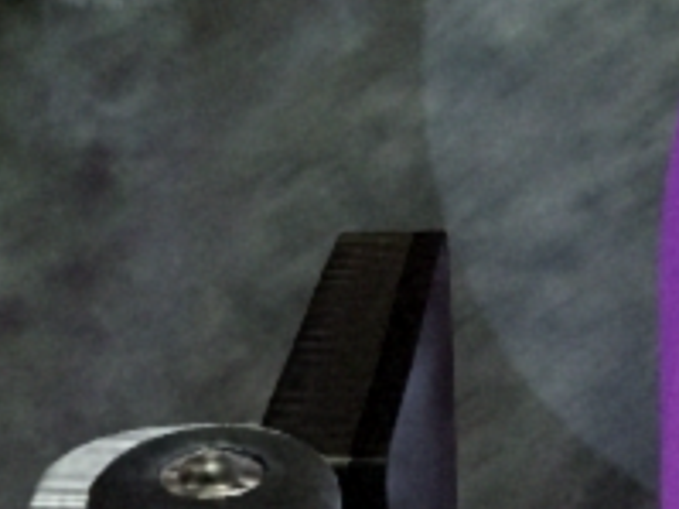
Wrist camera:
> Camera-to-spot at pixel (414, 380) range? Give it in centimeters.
about 12.3 cm
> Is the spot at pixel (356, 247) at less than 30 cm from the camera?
yes
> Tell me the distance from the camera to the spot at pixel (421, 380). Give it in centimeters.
about 12.7 cm
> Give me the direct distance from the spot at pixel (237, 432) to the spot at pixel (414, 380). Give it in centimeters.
about 1.8 cm
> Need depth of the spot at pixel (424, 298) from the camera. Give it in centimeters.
about 13.1 cm
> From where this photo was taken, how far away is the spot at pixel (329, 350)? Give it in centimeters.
about 12.5 cm
